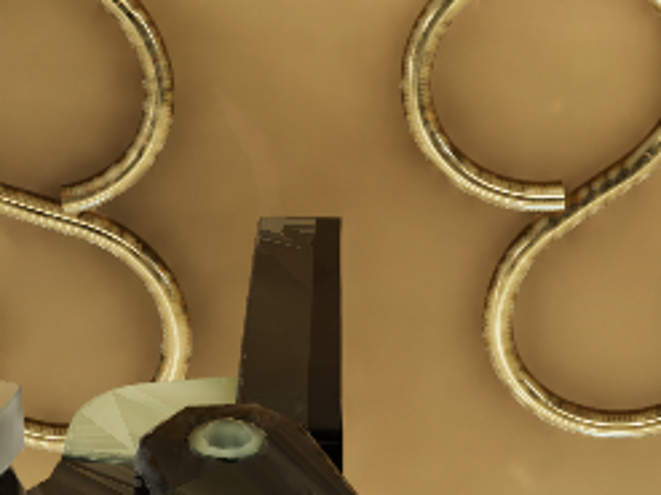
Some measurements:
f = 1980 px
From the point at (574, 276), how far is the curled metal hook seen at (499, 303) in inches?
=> Approximately 0.4 inches
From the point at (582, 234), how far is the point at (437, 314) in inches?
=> Approximately 0.8 inches
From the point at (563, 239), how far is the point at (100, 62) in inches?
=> Approximately 2.5 inches
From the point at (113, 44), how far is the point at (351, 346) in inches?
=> Approximately 2.1 inches
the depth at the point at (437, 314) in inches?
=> Approximately 10.2 inches
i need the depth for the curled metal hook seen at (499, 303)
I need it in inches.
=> Approximately 10.0 inches
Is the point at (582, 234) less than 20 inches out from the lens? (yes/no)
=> Yes
